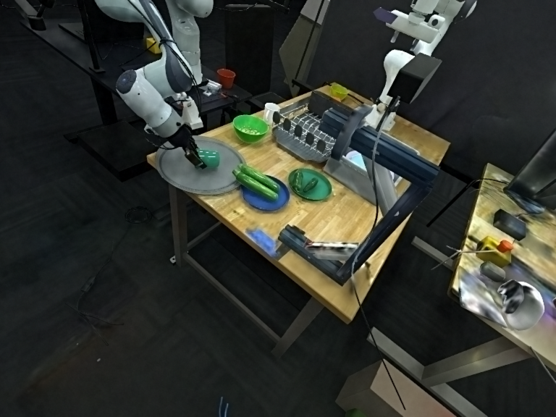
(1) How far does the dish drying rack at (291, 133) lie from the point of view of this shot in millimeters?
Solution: About 1278 mm from the camera.
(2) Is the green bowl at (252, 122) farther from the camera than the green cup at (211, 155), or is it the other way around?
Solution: The green bowl is more distant.
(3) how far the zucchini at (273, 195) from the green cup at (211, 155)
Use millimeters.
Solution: approx 270 mm
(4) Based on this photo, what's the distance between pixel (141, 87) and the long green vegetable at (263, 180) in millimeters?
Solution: They're about 463 mm apart.
